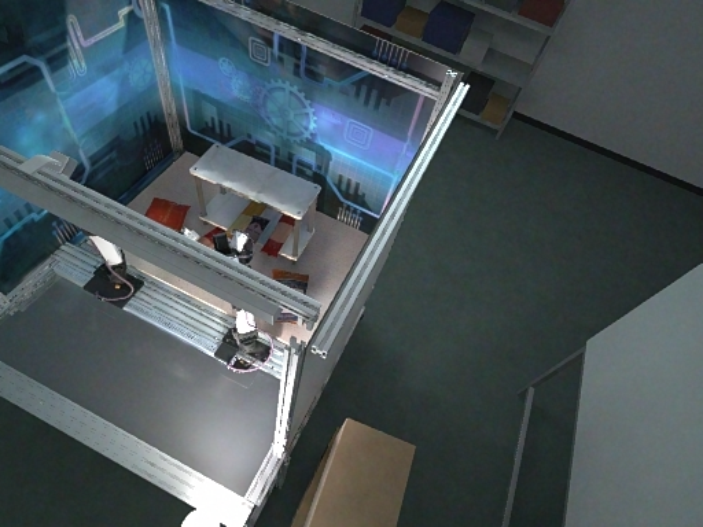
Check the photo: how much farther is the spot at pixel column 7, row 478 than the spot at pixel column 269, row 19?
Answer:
0.45 metres
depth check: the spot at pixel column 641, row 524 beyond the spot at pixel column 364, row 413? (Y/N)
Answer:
N
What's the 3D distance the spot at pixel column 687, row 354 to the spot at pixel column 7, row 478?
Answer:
2.81 metres
